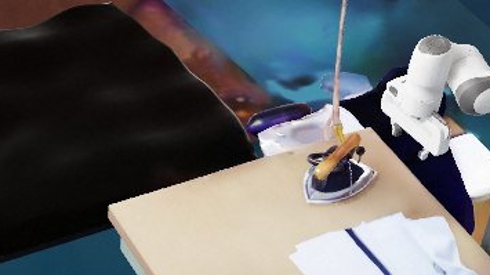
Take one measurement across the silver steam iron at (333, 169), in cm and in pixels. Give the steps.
Physical size ≈ 13.6 cm
Edge pixels: (325, 152), (348, 198)
Apparent size = sqrt((348 - 325)^2 + (198 - 152)^2) = 51 px
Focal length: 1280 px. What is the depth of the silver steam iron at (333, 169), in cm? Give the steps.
Distance from the camera = focal length * physical size / apparent size = 1280 * 13.6 / 51 = 341.3 cm
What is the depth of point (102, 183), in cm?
329.4
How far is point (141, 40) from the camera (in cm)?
378.6
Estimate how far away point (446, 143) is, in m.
2.885
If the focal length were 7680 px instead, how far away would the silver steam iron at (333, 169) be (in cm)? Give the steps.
Distance from the camera = focal length * physical size / apparent size = 7680 * 13.6 / 51 = 2048.0 cm
